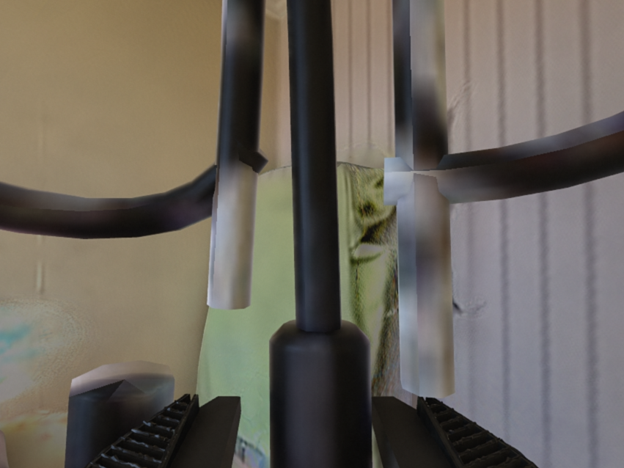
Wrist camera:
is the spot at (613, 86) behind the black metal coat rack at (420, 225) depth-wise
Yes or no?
yes
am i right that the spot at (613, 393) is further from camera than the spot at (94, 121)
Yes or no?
no
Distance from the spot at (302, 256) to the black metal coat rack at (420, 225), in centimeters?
3.7 centimeters
